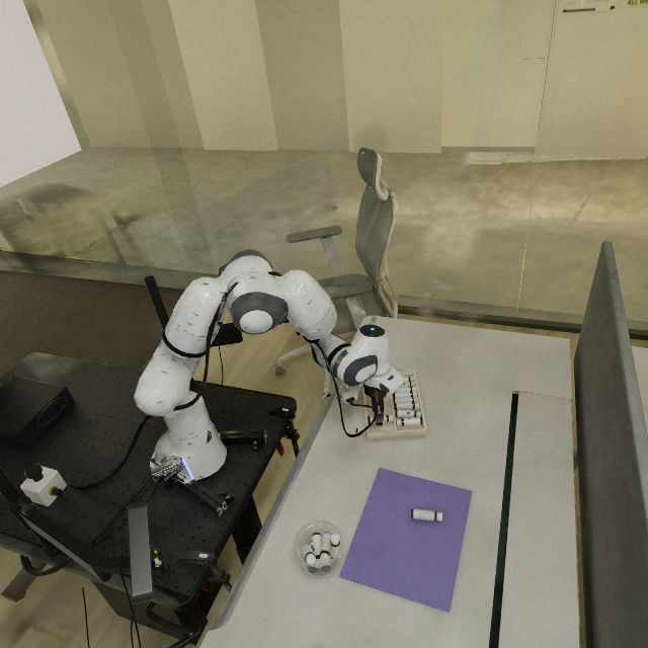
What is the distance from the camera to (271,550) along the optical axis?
1254 millimetres

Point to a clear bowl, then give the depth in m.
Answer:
(308, 529), 1.224 m

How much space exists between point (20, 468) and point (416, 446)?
3.927ft

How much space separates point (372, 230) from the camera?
2573 millimetres

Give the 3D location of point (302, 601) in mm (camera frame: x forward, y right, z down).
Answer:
(1144, -50, 645)

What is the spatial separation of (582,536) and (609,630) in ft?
1.20

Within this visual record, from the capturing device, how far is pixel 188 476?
136.4 cm

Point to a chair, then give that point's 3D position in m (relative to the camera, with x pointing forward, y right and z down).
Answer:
(376, 226), at (2.521, 0.266, -0.499)

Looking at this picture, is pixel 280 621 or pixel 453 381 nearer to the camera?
pixel 280 621

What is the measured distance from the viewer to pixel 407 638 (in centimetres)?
105.9

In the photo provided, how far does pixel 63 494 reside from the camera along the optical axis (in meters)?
1.40

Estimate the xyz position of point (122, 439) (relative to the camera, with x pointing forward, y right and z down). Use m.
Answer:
(1.547, -0.634, 0.364)

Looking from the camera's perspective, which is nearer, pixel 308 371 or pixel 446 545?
pixel 446 545

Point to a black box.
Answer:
(23, 428)

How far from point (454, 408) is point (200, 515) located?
82.2cm

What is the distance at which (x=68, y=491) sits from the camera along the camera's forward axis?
1404 millimetres

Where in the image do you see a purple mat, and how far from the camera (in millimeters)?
[391,567], 1183 millimeters

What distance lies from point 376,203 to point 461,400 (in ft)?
4.18

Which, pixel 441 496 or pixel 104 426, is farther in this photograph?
pixel 104 426

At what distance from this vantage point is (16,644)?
1832 millimetres

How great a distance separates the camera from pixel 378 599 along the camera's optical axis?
3.704 feet
